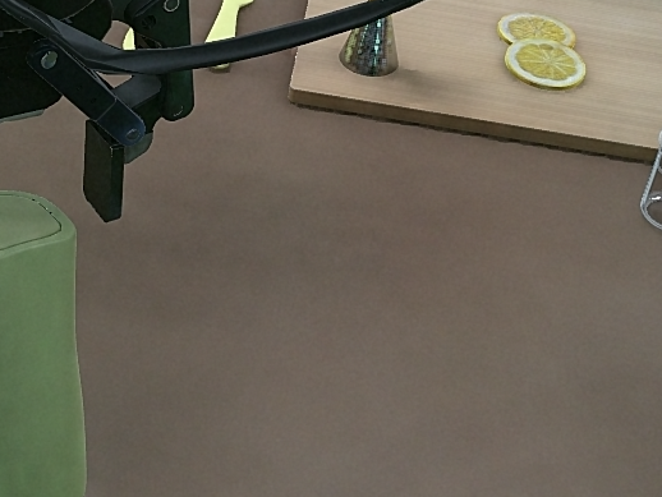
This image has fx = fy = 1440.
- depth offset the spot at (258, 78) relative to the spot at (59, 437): 46.3 cm
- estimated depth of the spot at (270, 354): 83.0 cm
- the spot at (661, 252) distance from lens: 95.2 cm
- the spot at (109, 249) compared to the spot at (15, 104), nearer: the spot at (15, 104)
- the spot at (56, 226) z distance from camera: 54.4 cm
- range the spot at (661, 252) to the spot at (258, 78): 31.2 cm
